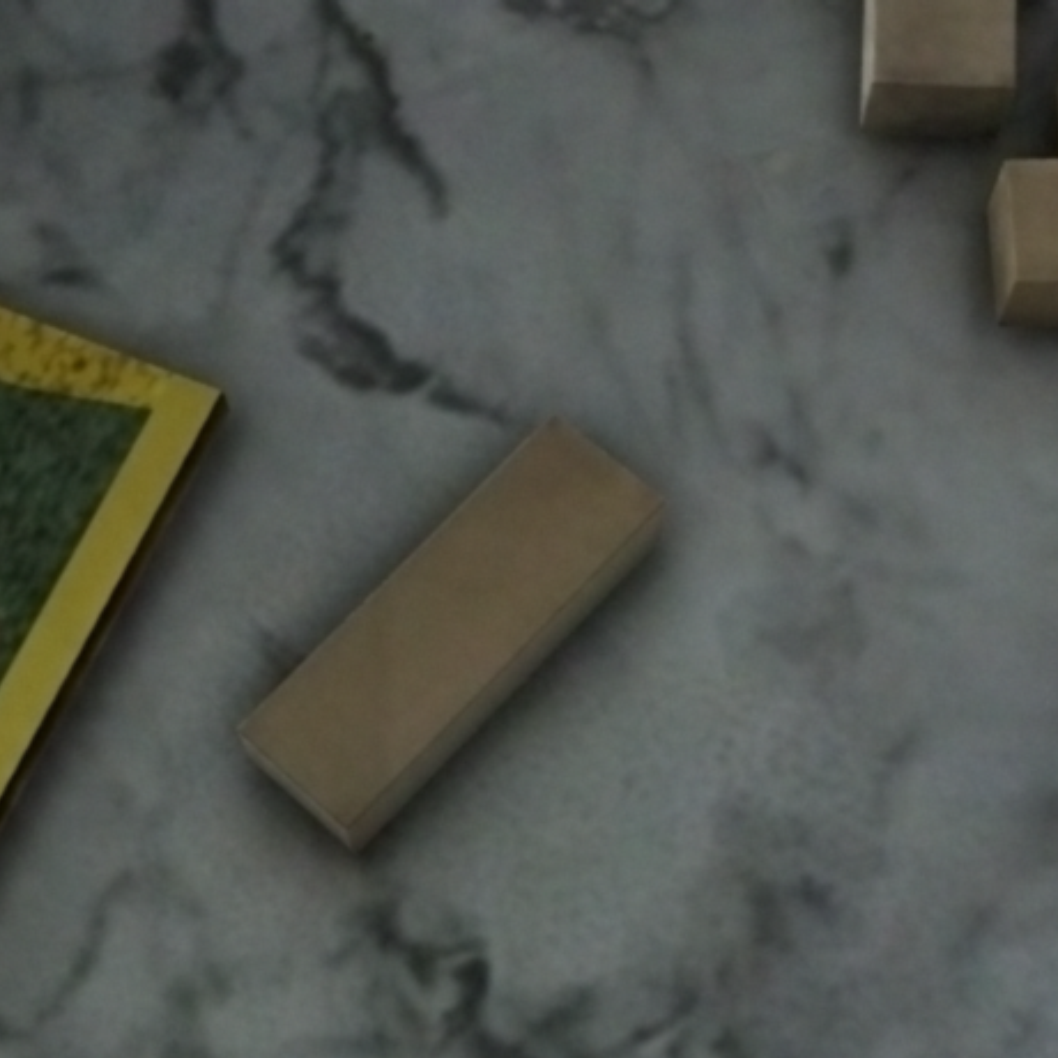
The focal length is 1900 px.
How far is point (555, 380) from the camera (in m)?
0.335
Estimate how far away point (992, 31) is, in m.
0.336
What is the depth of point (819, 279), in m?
0.338
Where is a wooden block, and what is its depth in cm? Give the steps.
Location: (376, 677)
Edges: (292, 795), (616, 461)
Size in pixels = sqrt((616 - 292)**2 + (795 - 461)**2) = 465 px
True size ~ 7.7 cm
Depth = focal length * true size / size in pixels = 1900 * 7.7 / 465 = 31.5 cm
